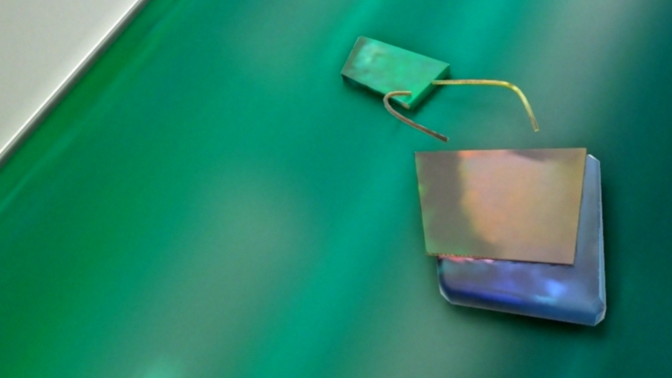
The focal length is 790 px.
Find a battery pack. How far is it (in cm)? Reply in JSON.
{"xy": [525, 244], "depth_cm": 24.1}
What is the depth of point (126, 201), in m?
0.28
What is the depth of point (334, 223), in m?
0.27
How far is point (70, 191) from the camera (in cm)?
28.6
